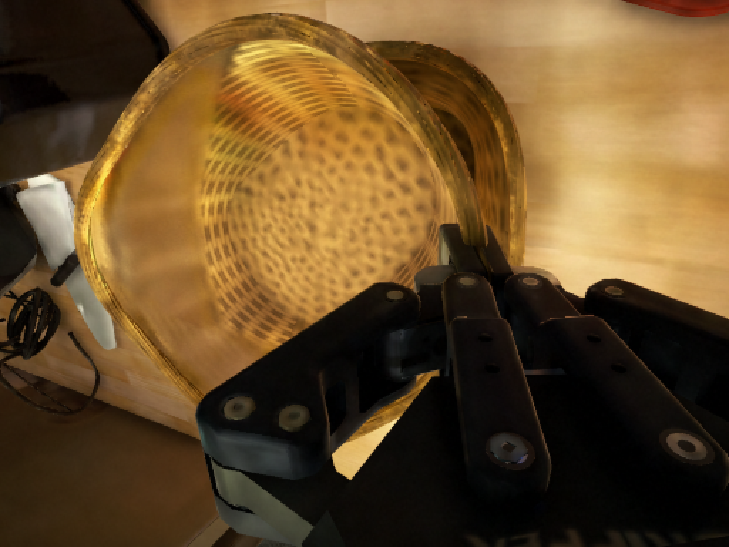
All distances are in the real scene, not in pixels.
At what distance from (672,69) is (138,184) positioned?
0.820 feet

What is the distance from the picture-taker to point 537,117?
0.849 feet

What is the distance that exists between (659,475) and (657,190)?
0.710 feet

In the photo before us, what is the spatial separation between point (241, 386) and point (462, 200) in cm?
8.3

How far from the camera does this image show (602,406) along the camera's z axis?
83mm

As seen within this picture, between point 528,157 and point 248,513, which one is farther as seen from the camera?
point 528,157

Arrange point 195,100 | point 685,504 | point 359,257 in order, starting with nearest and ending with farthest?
point 685,504, point 195,100, point 359,257

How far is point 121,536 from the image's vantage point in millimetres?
437

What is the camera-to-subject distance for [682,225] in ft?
0.82

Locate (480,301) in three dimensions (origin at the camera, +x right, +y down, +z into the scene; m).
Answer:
(0.027, 0.006, 0.117)

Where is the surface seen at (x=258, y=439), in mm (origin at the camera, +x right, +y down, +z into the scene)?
(-17, 27, 82)

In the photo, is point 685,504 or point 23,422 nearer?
point 685,504

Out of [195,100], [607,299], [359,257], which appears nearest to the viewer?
[607,299]

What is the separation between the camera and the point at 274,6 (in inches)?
11.71

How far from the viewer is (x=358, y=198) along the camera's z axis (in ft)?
0.77

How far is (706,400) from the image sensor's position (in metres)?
0.11

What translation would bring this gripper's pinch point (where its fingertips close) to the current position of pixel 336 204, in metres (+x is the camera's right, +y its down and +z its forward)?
(-0.046, -0.025, 0.072)

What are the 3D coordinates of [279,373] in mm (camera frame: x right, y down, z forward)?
(-16, 19, 95)

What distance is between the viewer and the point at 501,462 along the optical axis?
7.1cm

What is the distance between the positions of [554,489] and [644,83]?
22.2 cm

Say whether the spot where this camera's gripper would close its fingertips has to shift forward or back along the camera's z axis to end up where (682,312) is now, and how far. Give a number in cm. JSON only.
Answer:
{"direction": "back", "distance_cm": 5.9}

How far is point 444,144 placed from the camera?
139 millimetres

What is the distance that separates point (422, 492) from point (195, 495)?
48.3 centimetres

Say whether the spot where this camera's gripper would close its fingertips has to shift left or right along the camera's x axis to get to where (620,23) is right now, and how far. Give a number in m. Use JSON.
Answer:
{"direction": "right", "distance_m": 0.081}

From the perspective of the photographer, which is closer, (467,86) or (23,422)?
(467,86)

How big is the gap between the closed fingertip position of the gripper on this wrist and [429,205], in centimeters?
5.6

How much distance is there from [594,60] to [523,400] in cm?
21.2
